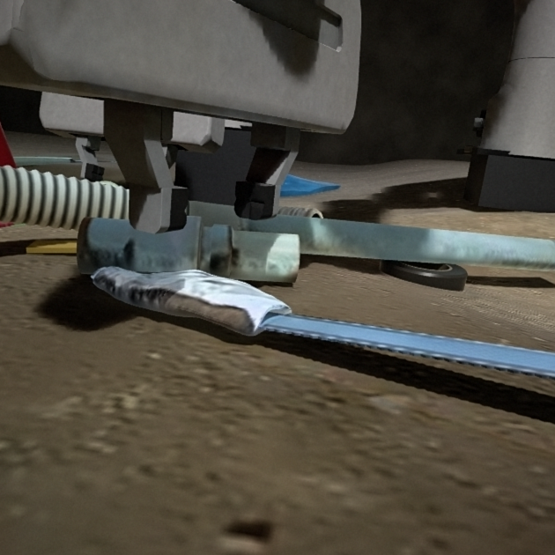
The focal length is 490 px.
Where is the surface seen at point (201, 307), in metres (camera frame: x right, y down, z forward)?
(-0.033, 0.013, 0.216)

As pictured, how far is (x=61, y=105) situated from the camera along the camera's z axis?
0.510 m

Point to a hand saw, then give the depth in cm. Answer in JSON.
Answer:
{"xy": [249, 313], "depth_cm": 20.9}

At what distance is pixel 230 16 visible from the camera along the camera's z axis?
0.583ft

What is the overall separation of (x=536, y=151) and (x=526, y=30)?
0.588 ft

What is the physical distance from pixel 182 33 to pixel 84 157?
1.289ft

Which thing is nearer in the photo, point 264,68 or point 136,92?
point 136,92

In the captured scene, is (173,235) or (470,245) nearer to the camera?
(173,235)

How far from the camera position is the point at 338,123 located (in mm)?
267

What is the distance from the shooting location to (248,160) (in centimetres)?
81.7

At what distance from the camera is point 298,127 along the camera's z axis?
0.240 meters

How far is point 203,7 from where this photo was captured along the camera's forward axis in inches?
6.52

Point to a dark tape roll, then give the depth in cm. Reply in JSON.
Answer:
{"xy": [443, 272], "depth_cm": 38.6}

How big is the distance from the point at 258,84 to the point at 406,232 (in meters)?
0.234

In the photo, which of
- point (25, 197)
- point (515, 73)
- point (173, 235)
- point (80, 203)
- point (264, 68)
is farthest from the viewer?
point (515, 73)

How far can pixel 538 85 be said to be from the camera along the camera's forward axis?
2.379 feet

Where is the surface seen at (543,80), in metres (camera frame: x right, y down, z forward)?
(0.389, -0.289, 0.722)

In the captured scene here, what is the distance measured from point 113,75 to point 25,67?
2.5 centimetres

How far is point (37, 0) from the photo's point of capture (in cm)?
11.8
